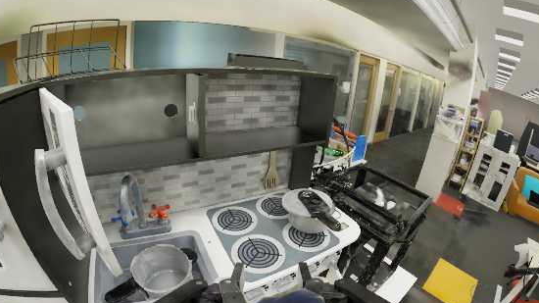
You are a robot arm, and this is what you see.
[request] what's the side-to-side gap from the fingers to the silver pot at (315, 227)
Measure in meters.
[reply] Should be 0.106 m to the right.
[request] what's the side-to-side gap from the fingers to the grey lid at (307, 204)
Measure in meters.
[reply] Should be 0.086 m to the right.
[request] what's the side-to-side gap from the fingers to the grey pot at (163, 268)
Measure in meters.
[reply] Should be 0.251 m to the left.
[request] what's the side-to-side gap from the fingers to point (269, 273)
Measure in meters.
[reply] Should be 0.004 m to the left.
[request] what's the side-to-side gap from the fingers to point (219, 153)
Measure in meters.
[reply] Should be 0.099 m to the left.
[request] what's the side-to-side gap from the fingers to point (316, 233)
Measure in meters.
[reply] Should be 0.112 m to the right.
